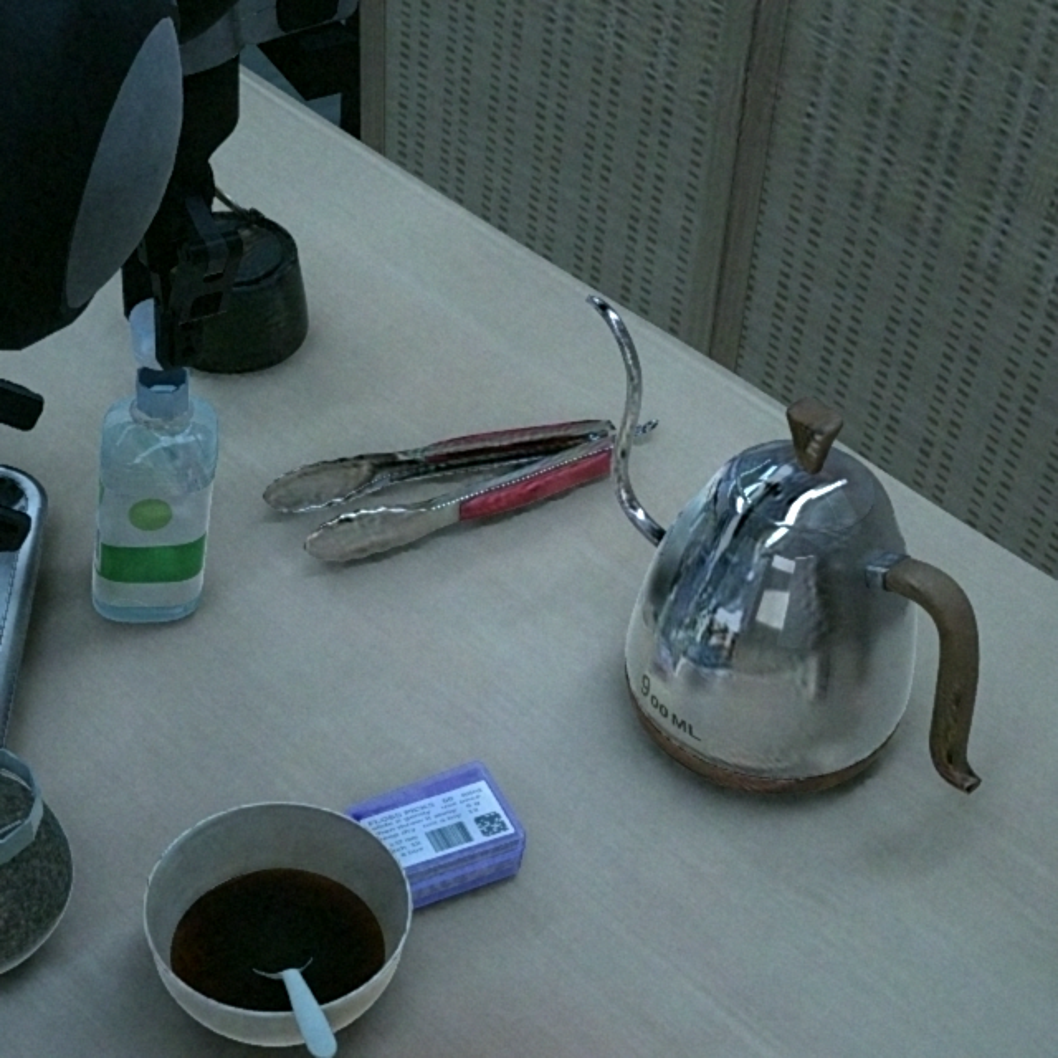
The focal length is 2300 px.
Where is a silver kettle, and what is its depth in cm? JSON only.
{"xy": [774, 705], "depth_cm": 110.9}
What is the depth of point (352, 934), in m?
1.049
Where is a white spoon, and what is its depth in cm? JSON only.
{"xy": [309, 1020], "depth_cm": 95.5}
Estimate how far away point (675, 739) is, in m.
1.149
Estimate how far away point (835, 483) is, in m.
1.090
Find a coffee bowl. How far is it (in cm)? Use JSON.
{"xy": [331, 883], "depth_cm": 107.0}
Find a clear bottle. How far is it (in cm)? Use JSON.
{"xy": [149, 495], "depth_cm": 115.1}
